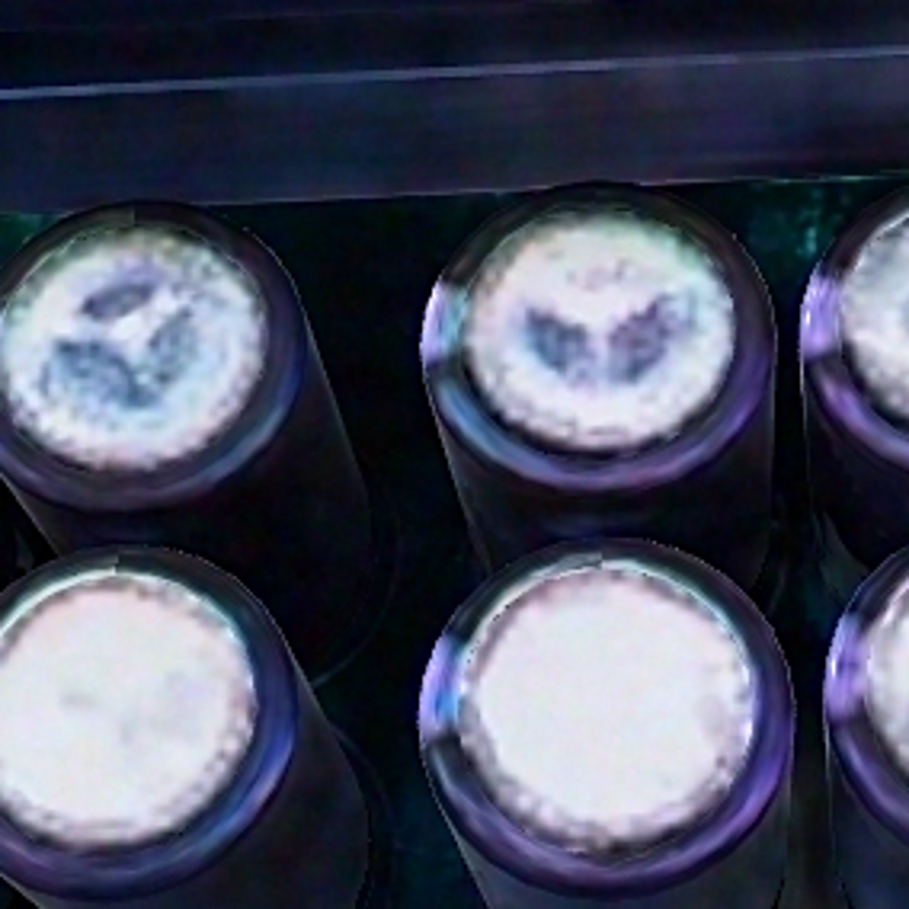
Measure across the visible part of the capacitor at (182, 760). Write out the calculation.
True size ≈ 3.3 cm
Edge pixels: (38, 905), (290, 653)
Size in pixels = sqrt((290 - 38)^2 + (905 - 653)^2) = 356 px
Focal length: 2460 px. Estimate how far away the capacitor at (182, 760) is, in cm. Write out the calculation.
Distance = focal length * true size / size in pixels = 2460 * 3.3 / 356 = 22.8 cm
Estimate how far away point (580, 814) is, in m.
0.225
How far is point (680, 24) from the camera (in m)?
0.326
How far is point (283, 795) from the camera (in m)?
0.231
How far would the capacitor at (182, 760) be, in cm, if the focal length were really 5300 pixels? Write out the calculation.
Distance = focal length * true size / size in pixels = 5300 * 3.3 / 356 = 49.1 cm
